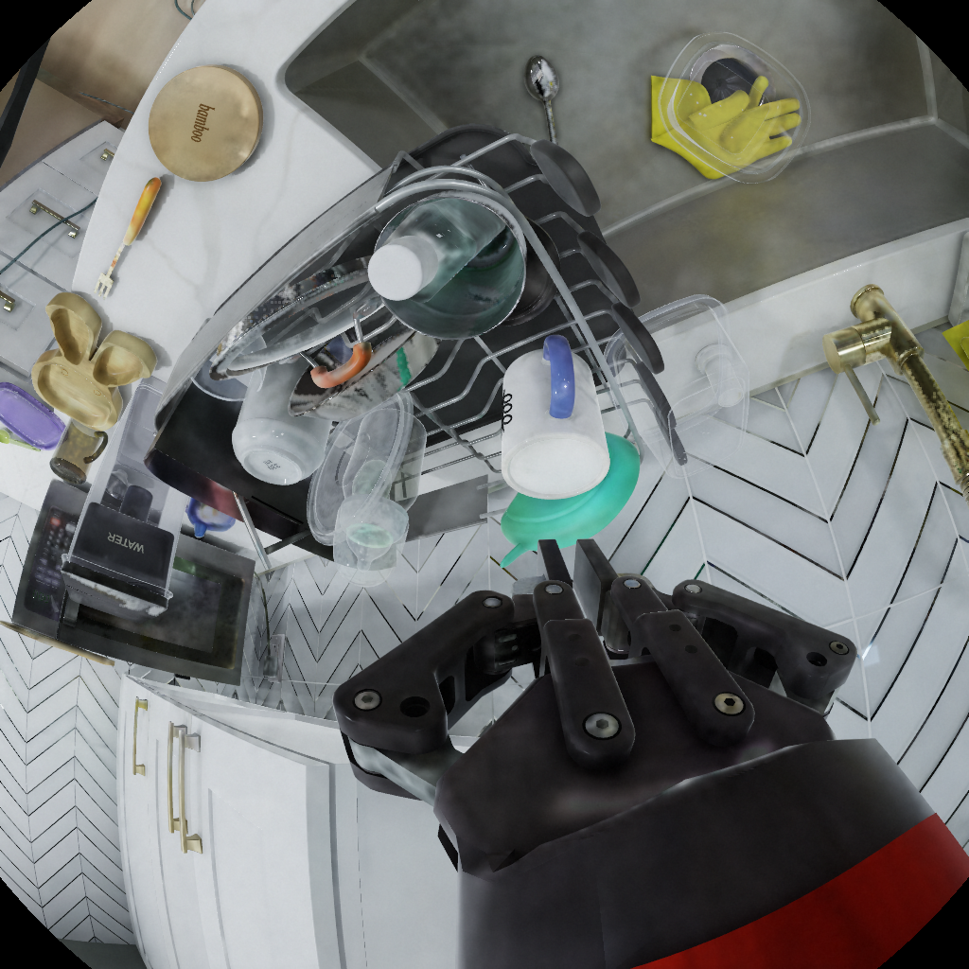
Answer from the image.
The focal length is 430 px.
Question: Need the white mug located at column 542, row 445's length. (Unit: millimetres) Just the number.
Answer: 122

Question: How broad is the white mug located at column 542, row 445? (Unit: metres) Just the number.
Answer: 0.077

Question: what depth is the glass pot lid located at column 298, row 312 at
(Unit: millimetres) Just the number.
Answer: 189

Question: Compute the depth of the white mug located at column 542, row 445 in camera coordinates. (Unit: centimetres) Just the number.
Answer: 29.6

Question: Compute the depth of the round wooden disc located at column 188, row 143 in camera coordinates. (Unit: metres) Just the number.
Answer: 0.186

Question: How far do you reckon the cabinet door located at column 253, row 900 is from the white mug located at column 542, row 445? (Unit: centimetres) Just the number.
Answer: 47.6

